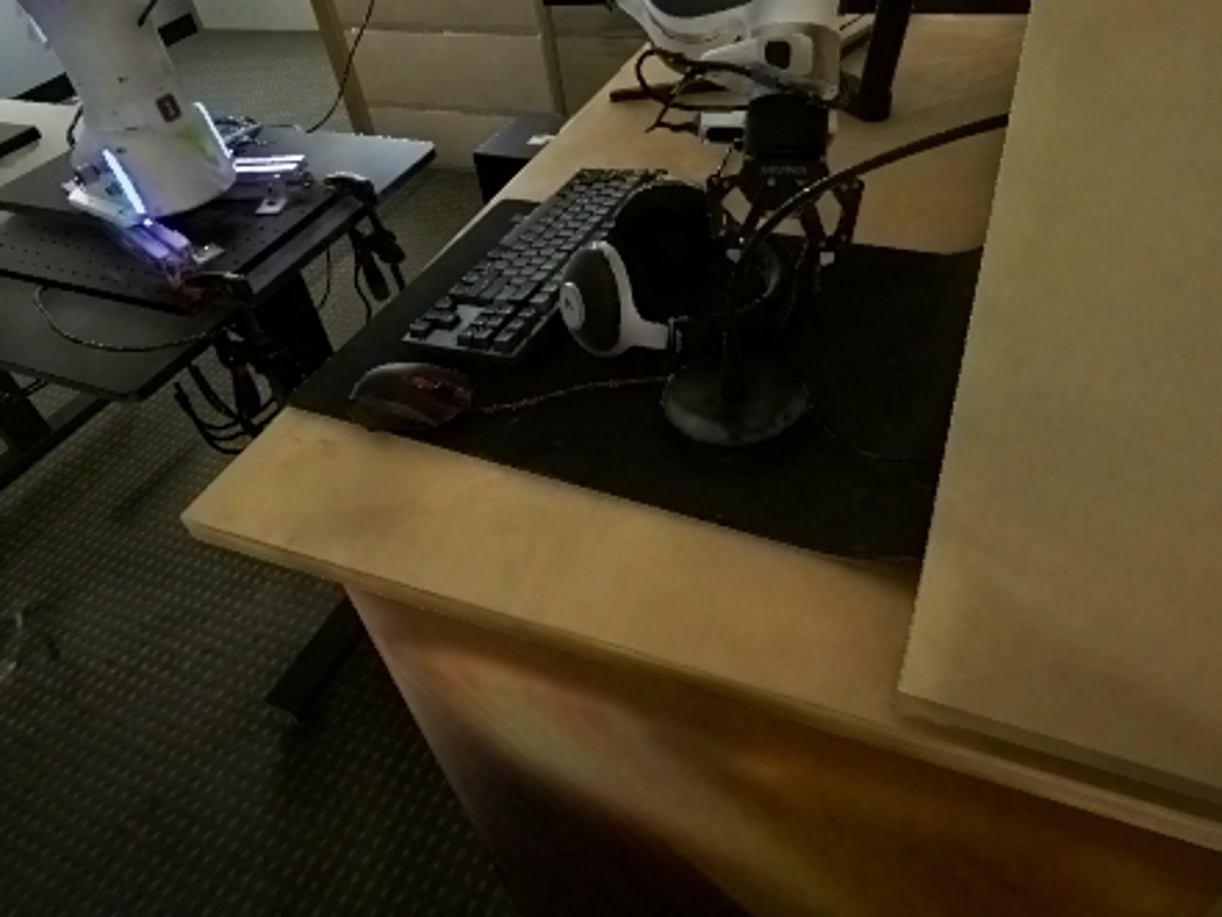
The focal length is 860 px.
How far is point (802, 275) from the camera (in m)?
0.86
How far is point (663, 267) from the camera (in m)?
0.86
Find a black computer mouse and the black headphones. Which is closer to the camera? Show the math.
Black computer mouse: pixel (444, 392), depth ~ 74.9 cm
Black headphones: pixel (674, 236), depth ~ 85.7 cm
Compare the depths: 74.9 < 85.7
Closer: black computer mouse
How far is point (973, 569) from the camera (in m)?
0.41
